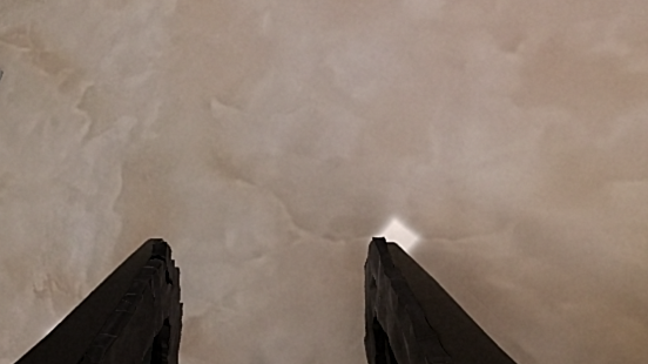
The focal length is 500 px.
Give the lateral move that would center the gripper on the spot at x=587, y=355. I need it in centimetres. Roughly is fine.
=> Right: 8 centimetres.
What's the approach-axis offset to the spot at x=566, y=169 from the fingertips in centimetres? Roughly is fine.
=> Approximately 5 centimetres.
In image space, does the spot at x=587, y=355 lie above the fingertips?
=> No.
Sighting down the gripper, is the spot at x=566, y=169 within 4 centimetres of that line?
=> No.
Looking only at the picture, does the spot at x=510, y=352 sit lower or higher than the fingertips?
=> Lower.
